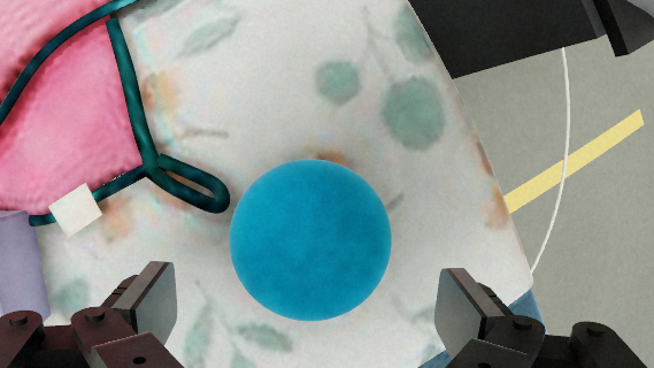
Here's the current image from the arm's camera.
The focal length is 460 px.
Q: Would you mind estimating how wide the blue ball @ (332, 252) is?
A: It's about 5.6 cm across.
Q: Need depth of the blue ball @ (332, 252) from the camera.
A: About 14.5 cm from the camera.
